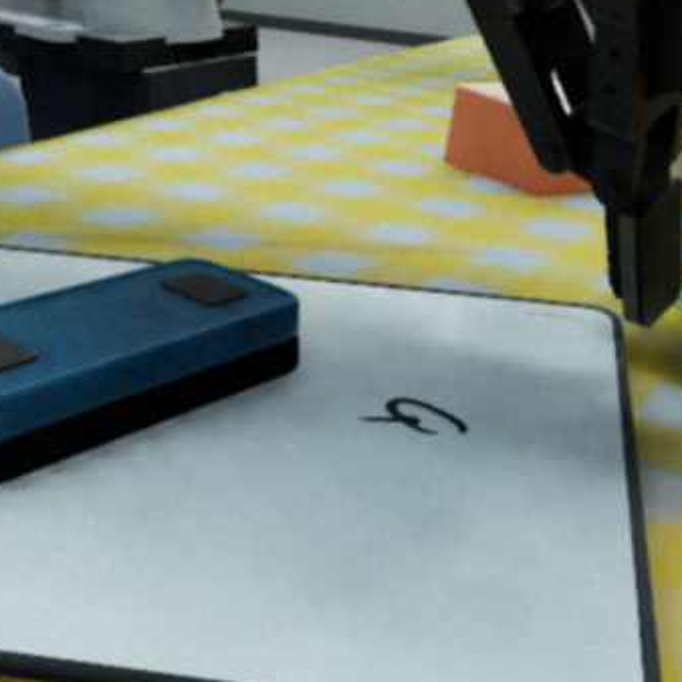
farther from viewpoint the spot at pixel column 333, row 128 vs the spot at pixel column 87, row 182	spot at pixel column 333, row 128
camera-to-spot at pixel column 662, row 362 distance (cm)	34
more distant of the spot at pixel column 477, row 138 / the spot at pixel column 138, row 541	spot at pixel column 477, row 138
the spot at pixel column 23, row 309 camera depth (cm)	30
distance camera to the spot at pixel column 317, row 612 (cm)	21
